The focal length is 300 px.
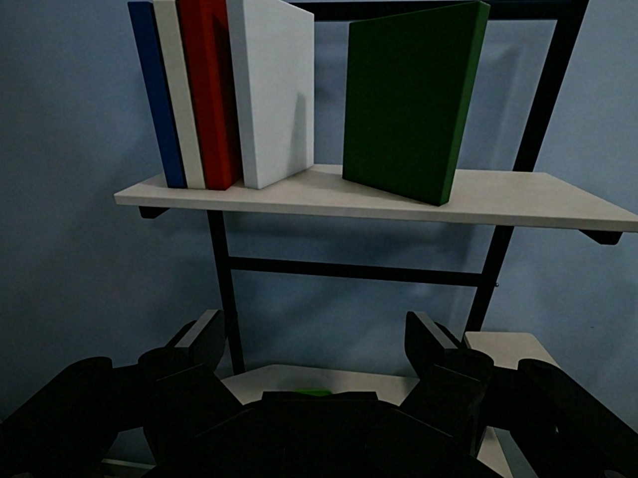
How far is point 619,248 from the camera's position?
1.839ft

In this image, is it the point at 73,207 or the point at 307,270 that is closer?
the point at 307,270

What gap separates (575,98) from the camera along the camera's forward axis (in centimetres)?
46.4

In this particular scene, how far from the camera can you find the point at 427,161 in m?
0.322

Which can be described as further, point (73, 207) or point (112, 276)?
point (112, 276)

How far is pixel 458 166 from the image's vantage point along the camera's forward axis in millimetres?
527

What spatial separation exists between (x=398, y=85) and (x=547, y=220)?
207 millimetres

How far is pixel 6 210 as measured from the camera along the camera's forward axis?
2.222 ft

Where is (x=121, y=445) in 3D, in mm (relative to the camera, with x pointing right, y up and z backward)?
(-700, -734, -1080)

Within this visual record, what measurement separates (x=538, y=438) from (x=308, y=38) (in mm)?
454

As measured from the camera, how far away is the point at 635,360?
668mm

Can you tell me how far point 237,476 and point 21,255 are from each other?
97.9 cm

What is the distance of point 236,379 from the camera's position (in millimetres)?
718

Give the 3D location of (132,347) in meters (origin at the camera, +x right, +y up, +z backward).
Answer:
(-0.513, -0.299, -0.837)

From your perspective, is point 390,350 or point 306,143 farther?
point 390,350

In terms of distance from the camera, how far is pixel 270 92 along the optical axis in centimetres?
35.3

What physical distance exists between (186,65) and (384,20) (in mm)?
208
